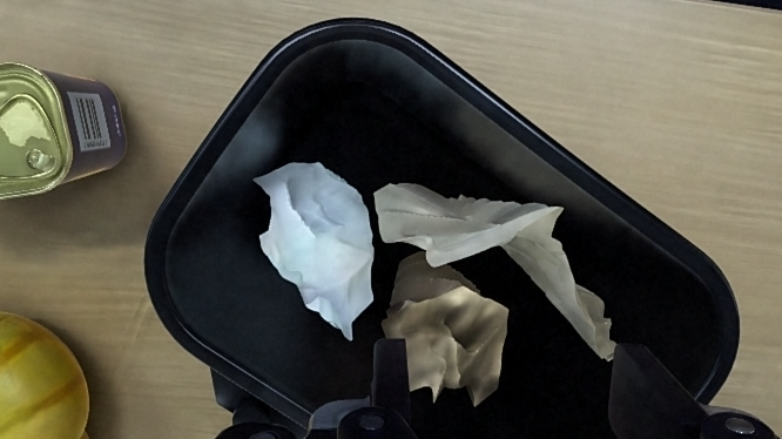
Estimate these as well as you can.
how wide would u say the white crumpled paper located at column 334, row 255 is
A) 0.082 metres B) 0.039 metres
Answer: B
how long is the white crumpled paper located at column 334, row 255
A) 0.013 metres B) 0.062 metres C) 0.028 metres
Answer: B
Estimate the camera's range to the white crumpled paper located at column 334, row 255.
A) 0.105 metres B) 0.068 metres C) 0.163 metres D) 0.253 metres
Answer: D
